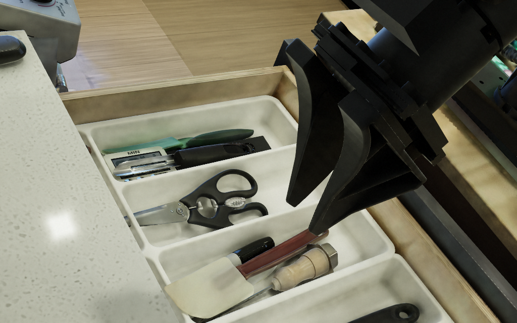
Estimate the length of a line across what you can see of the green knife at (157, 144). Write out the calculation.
True span ≈ 20.9 cm
Edges: (101, 152), (253, 132)
Span in pixels = √((253 − 101)² + (152 − 132)²) = 153 px
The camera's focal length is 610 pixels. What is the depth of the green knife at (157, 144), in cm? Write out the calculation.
Depth = focal length × true span ÷ span in pixels = 610 × 20.9 ÷ 153 = 83.3 cm
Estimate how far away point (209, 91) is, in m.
0.781
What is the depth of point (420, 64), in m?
0.330
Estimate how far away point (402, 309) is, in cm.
68.8
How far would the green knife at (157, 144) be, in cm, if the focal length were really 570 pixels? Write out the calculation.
Depth = focal length × true span ÷ span in pixels = 570 × 20.9 ÷ 153 = 77.9 cm
